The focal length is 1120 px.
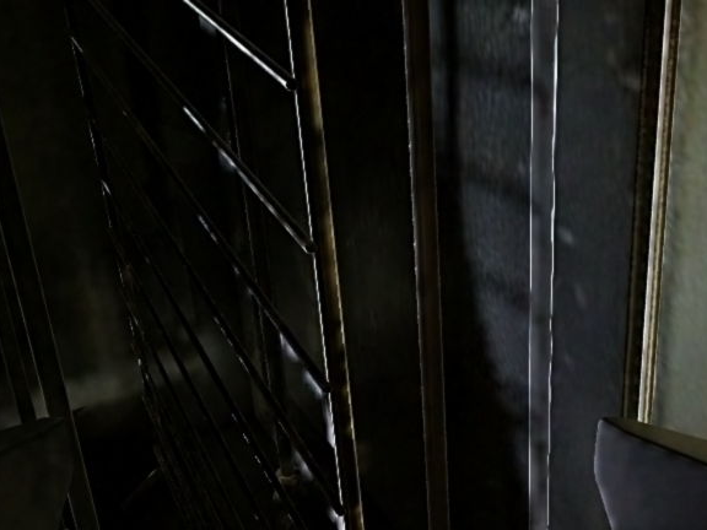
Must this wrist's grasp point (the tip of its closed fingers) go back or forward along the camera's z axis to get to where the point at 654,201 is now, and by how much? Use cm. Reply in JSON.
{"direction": "forward", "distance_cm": 3.6}

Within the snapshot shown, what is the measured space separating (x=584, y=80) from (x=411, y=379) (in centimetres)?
16.0

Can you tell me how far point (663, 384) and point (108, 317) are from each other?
1.021ft

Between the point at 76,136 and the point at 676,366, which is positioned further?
the point at 76,136

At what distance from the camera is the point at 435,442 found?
12.55 inches

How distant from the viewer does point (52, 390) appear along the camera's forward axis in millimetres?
284

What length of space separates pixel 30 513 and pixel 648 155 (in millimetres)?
131

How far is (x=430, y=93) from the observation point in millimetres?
269

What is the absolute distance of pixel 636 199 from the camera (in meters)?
0.220

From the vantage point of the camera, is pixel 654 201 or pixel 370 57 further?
pixel 370 57

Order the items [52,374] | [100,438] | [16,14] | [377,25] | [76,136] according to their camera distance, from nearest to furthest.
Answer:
[52,374], [377,25], [16,14], [76,136], [100,438]

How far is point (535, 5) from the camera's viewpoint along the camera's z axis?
24.1cm

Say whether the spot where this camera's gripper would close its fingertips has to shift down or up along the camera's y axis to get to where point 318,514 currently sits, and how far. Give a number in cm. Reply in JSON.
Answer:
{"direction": "down", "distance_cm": 7.8}

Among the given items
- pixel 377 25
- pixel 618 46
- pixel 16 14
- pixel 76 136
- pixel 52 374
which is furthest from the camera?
pixel 76 136

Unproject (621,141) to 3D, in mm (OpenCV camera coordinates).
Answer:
(52, -24, 219)

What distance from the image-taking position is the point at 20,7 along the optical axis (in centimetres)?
42.0

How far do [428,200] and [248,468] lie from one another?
0.851 ft

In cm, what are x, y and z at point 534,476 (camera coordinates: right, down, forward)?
(4.8, 5.7, 30.1)

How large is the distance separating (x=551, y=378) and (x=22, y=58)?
0.260m

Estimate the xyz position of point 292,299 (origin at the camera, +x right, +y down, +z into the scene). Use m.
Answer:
(-0.025, 0.014, 0.454)

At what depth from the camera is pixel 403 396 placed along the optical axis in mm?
374

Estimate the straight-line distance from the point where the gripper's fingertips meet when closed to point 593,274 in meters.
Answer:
0.084

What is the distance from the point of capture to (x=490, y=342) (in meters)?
0.305

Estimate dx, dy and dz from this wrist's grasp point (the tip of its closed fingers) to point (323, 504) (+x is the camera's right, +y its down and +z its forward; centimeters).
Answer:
(-0.9, 7.4, 29.4)

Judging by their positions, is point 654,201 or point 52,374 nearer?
point 654,201

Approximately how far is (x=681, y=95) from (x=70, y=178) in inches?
12.16

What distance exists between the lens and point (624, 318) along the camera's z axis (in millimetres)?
235
